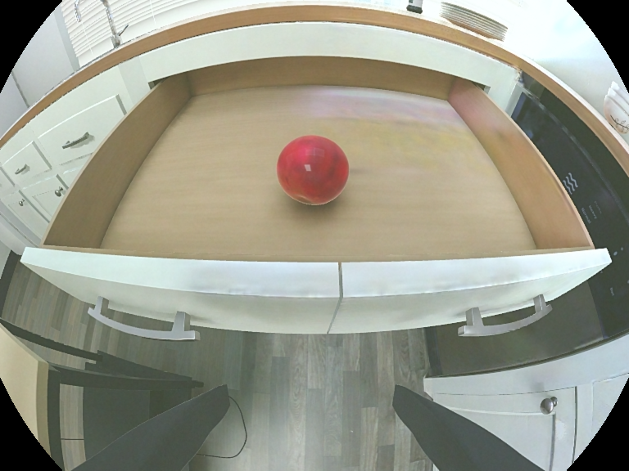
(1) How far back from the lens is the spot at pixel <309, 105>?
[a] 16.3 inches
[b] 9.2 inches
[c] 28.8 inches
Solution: a
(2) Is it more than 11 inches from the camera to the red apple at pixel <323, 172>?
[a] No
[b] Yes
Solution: a
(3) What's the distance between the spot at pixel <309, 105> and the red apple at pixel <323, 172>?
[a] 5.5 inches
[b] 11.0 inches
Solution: b
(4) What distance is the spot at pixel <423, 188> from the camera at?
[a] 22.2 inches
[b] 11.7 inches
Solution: b
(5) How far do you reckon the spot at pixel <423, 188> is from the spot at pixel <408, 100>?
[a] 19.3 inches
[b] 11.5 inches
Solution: b
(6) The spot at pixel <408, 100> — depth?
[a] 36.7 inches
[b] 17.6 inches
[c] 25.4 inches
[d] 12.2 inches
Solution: b
